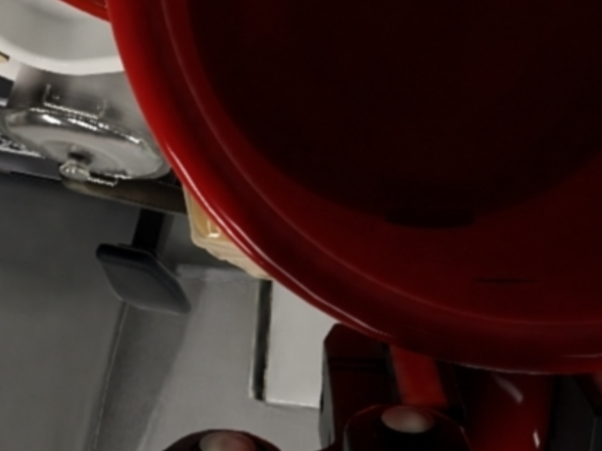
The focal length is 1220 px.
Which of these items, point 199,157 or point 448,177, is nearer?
point 199,157

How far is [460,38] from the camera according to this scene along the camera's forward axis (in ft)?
0.651

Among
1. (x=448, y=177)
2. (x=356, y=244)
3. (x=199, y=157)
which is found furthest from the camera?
(x=448, y=177)

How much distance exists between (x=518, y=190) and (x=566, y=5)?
31 mm

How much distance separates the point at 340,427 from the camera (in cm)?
13.3

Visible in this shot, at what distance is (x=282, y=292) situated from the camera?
160.0 cm

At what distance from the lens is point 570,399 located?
0.461ft

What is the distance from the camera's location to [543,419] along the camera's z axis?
0.146 m

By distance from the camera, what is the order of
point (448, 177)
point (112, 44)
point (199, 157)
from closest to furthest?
point (199, 157), point (448, 177), point (112, 44)

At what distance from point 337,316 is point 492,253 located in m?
0.049

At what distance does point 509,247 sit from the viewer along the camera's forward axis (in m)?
0.169

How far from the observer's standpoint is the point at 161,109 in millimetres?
117

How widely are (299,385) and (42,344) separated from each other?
1.346 feet

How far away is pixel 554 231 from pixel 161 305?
57.49 inches

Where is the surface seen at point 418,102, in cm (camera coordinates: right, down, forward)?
(1.9, -2.0, 19.9)

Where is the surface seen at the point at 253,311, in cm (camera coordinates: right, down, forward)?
(-6.9, 12.3, 176.0)

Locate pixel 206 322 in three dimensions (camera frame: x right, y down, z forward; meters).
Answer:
(-0.140, 0.144, 1.801)

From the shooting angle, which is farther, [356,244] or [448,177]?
[448,177]

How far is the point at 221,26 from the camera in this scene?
19.6cm

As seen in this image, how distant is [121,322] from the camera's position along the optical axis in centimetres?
172.1

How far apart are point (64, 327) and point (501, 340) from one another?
5.475 ft

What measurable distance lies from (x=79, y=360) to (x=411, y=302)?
1.648 m

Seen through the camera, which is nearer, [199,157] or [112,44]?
[199,157]
